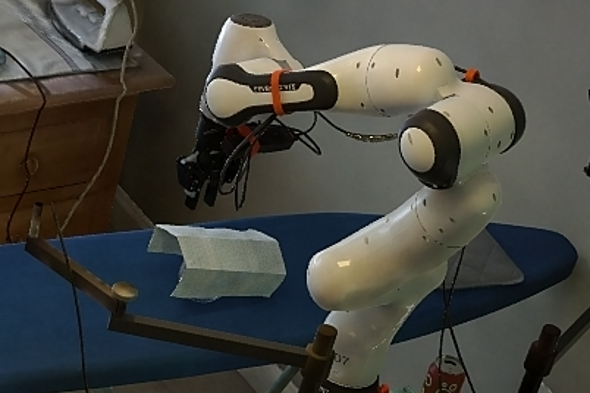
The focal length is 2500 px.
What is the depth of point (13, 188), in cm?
543.1
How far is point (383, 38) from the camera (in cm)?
514.8
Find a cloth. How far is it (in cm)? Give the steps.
Pixel: (204, 273)
Edge pixels: (216, 228), (216, 297)
Apparent span = 297 - 228 = 69 px
Real span ~ 12.2 cm
Distance from the camera = focal length * real span / apparent span = 2500 * 12.2 / 69 = 442.0 cm
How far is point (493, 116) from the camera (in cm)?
372.0
